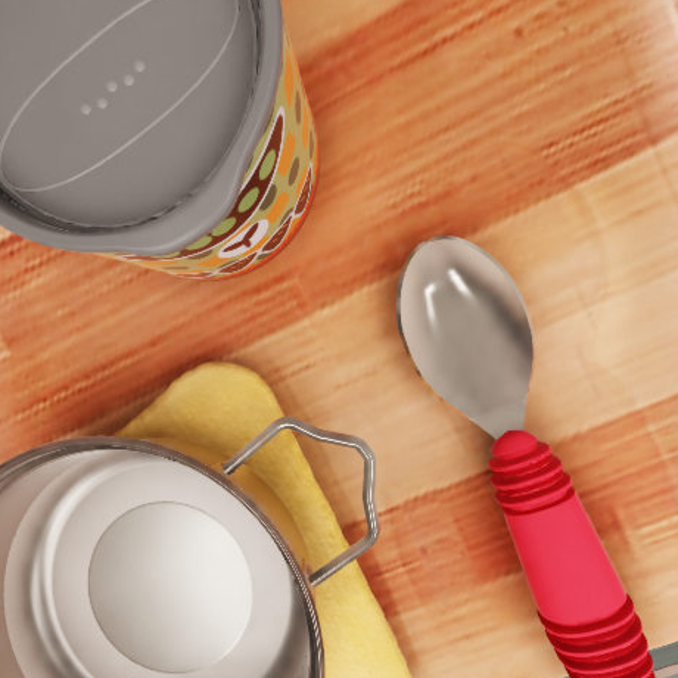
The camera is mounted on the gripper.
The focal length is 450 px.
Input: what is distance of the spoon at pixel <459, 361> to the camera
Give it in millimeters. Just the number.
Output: 131
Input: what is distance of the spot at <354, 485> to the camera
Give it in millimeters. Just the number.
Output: 138
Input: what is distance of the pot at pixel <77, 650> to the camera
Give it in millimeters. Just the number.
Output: 128
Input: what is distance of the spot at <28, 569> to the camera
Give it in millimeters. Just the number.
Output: 127
